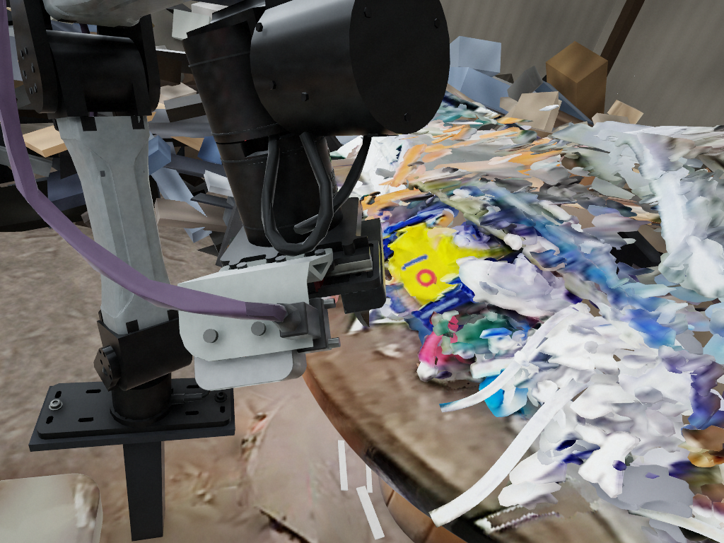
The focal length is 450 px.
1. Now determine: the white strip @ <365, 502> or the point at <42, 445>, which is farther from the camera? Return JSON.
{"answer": "white strip @ <365, 502>"}
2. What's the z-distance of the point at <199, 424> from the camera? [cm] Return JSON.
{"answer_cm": 53.3}
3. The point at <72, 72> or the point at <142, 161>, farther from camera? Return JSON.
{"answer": "point at <142, 161>"}
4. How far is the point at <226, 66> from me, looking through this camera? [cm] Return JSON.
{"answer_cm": 20.2}
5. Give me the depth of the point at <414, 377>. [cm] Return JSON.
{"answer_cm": 42.3}
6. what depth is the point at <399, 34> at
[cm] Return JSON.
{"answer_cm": 16.0}
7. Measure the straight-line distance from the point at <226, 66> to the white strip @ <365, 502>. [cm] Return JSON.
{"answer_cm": 77.5}
